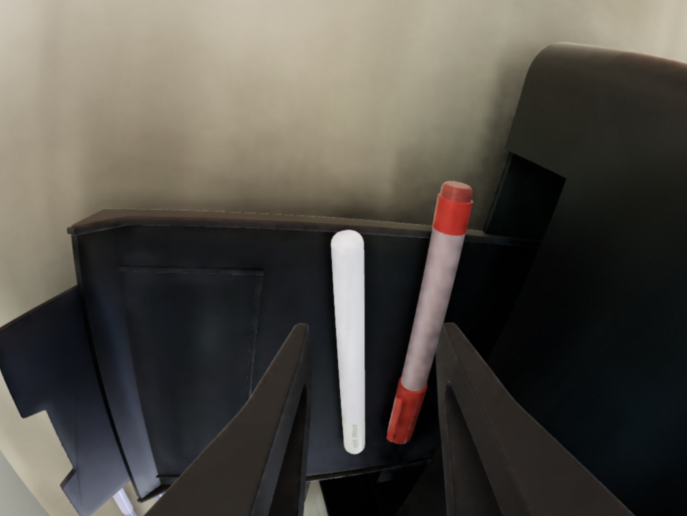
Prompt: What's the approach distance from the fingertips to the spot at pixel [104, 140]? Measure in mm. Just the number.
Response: 61

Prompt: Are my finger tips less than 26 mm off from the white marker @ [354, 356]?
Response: Nope.

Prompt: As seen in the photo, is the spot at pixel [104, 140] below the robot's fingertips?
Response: Nope.

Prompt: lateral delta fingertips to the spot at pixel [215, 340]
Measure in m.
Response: left: 0.062

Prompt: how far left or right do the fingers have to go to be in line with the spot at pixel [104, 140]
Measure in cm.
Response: left: 10.2

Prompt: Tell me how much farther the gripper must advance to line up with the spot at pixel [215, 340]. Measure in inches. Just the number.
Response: 1.1

